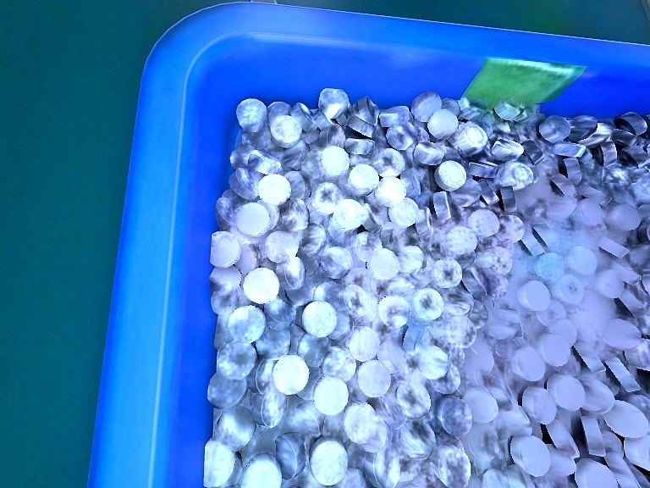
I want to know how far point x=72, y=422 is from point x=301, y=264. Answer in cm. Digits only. 8.4
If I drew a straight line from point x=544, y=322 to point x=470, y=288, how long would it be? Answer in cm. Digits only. 3.3
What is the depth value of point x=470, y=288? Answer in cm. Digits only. 10.3
